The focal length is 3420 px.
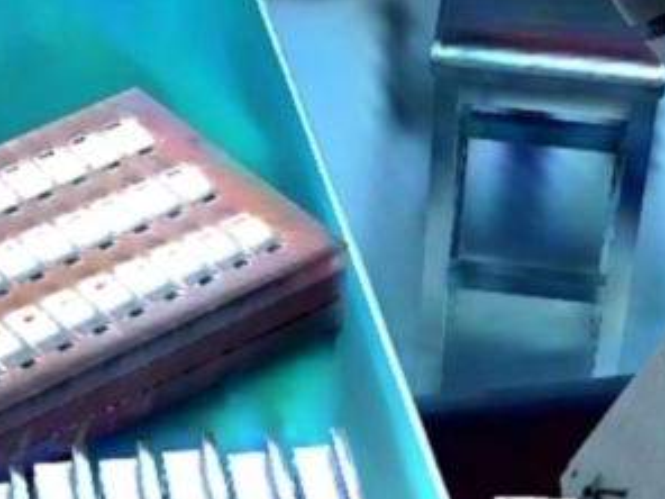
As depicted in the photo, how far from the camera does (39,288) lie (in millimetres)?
1827

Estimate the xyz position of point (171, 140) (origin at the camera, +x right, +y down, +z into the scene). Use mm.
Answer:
(-91, -62, 1941)

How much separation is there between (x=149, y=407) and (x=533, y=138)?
3.968ft

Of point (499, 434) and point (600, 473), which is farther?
point (499, 434)

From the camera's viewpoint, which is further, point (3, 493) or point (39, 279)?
point (39, 279)

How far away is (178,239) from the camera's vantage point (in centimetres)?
186.7

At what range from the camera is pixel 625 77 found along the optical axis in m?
2.673

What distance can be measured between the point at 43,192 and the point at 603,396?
0.456 metres

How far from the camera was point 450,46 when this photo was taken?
2696 mm

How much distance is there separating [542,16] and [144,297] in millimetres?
976

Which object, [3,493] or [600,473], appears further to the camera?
[3,493]

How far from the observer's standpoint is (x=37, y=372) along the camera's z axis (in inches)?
69.72

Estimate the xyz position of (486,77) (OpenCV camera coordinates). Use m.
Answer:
(0.121, -0.135, 2.684)

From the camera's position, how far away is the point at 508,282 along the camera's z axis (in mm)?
2809

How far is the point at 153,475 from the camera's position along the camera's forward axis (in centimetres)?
170.2

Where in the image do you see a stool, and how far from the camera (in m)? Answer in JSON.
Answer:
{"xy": [497, 50], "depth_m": 2.695}

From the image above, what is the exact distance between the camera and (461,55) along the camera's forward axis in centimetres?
268.7

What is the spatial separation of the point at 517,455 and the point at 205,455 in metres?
0.514
